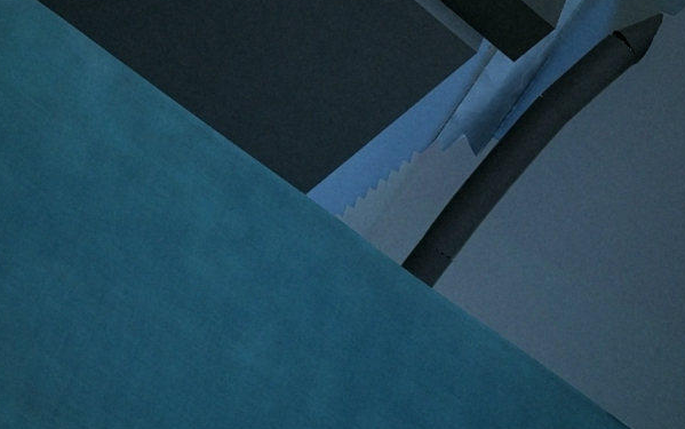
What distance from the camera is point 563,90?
44.29 inches

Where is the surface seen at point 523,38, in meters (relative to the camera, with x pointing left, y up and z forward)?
(-0.067, 0.066, 1.070)

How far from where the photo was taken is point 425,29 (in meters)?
1.07

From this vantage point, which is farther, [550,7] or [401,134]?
[401,134]

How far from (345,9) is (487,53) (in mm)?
165

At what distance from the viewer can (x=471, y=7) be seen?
3.503 ft

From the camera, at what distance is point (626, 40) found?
113.1cm

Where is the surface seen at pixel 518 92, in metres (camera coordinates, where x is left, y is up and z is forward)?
(-0.074, 0.052, 1.216)

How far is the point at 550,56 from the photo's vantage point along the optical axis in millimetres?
1215

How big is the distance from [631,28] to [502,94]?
0.318 ft

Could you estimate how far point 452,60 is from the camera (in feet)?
3.52

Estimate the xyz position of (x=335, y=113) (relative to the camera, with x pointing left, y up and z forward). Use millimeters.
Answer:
(3, 39, 1107)

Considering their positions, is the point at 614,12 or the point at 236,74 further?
the point at 614,12

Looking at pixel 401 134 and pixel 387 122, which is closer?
pixel 387 122

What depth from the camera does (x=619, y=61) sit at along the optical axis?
3.702 ft

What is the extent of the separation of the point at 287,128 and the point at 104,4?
0.282ft

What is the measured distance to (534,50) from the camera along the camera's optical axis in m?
1.22

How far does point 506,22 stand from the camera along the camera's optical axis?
106.8 centimetres

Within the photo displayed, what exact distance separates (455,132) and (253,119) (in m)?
0.12

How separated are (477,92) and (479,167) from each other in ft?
0.29

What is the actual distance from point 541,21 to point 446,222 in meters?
0.11
